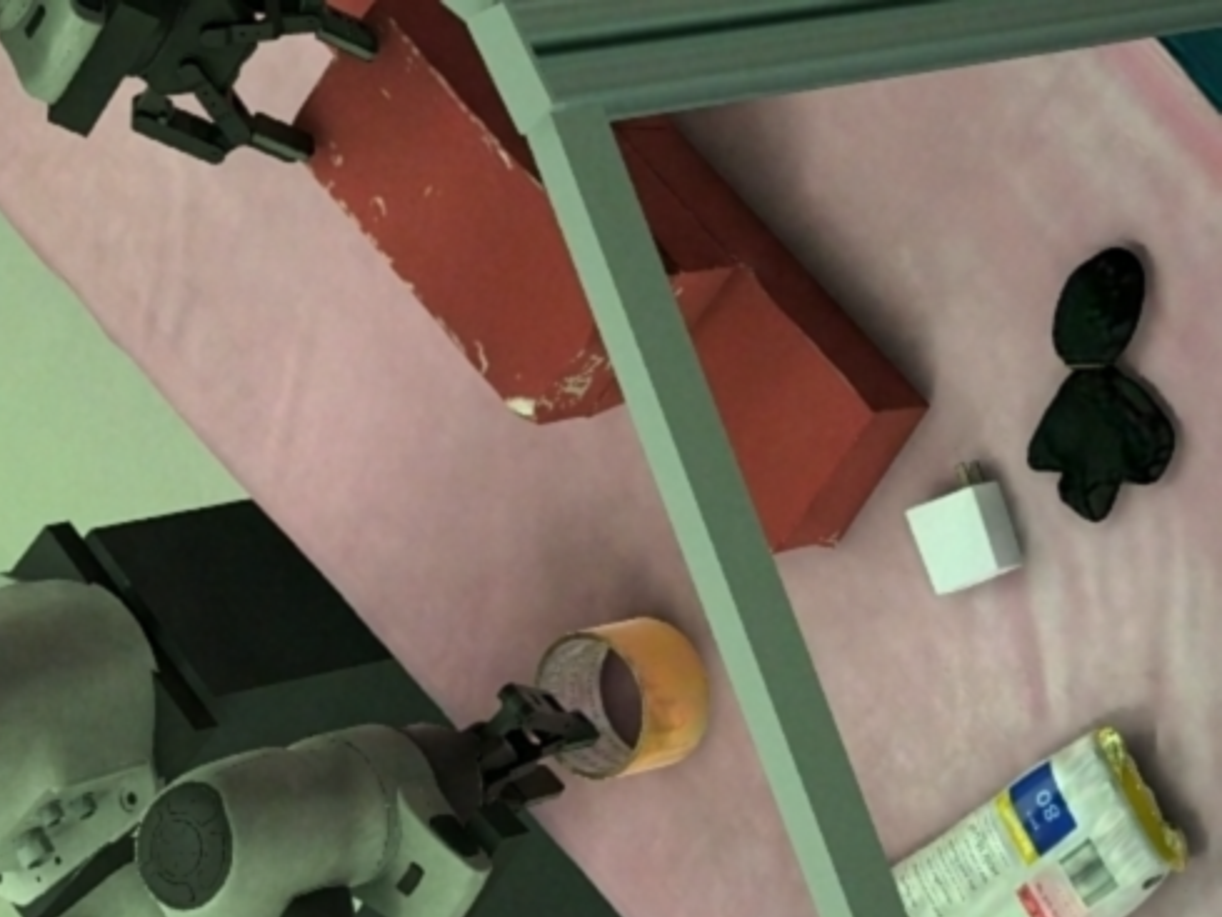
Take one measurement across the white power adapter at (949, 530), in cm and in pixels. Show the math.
True span ≈ 5.5 cm
Edge pixels: (917, 543), (1006, 509)
Span in the image = √((1006 - 917)² + (543 - 509)²) = 95 px
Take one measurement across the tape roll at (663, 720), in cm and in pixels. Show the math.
True span ≈ 8.8 cm
Edge pixels: (606, 624), (641, 771)
Span in the image = √((641 - 606)² + (771 - 624)²) = 151 px
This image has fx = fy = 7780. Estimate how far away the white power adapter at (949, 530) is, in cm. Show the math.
Depth = focal length · true span / span in the image = 7780 · 5.5 / 95 = 450.4 cm
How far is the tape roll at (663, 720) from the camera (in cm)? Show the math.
Depth = focal length · true span / span in the image = 7780 · 8.8 / 151 = 453.4 cm
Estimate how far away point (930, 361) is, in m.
4.43
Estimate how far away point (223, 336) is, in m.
4.78
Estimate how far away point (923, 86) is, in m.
4.41
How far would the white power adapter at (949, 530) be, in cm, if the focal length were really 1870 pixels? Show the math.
Depth = focal length · true span / span in the image = 1870 · 5.5 / 95 = 108.3 cm
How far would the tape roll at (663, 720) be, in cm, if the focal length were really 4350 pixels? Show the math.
Depth = focal length · true span / span in the image = 4350 · 8.8 / 151 = 253.5 cm
